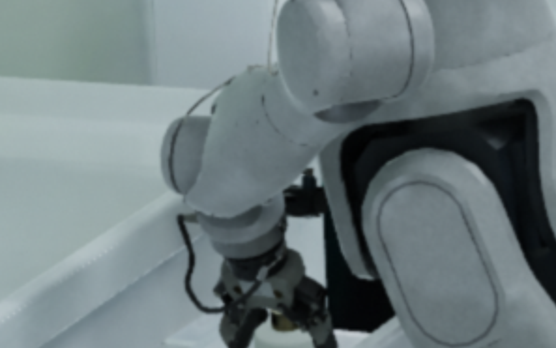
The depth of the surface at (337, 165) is 399 cm.
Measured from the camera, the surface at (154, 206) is 403 cm away.
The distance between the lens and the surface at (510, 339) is 393 cm.
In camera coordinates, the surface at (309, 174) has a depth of 409 cm.
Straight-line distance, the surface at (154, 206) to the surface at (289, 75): 40 cm.
